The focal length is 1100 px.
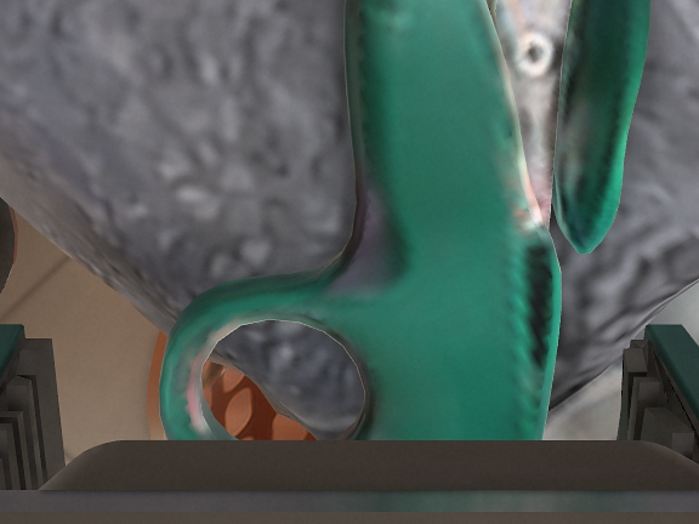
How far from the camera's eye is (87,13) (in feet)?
0.394

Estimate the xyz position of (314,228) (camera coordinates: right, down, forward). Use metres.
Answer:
(-0.004, -0.004, 0.131)

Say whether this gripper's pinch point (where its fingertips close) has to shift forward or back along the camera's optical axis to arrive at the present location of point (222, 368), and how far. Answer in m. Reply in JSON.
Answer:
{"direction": "forward", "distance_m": 0.636}

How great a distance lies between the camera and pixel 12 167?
13.7 cm

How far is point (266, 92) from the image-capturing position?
0.408 feet

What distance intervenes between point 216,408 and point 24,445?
0.631m

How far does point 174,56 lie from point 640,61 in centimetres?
5.0

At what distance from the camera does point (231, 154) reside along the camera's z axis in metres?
0.127

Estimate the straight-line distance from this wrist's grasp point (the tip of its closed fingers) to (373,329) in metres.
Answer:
0.012

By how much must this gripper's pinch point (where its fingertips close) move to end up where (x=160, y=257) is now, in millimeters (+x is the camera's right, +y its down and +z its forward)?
(-22, -19, 10)

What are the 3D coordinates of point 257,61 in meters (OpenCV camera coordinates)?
(-0.010, -0.022, 0.123)

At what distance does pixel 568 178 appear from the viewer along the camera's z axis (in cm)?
12.1

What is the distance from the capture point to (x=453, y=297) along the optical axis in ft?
0.409

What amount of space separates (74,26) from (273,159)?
27mm

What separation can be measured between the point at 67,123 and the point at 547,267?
0.188 ft

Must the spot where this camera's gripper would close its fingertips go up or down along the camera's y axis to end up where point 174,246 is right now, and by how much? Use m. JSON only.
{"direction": "up", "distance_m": 0.020}

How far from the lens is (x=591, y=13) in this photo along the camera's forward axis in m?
0.114

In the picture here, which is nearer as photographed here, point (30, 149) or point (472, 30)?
point (472, 30)

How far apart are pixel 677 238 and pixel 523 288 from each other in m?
0.021

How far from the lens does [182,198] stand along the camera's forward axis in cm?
13.0

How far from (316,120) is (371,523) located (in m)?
0.106

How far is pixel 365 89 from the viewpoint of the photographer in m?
0.115

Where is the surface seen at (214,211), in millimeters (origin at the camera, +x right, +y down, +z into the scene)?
(-16, -6, 130)

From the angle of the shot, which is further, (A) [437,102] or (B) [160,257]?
(B) [160,257]
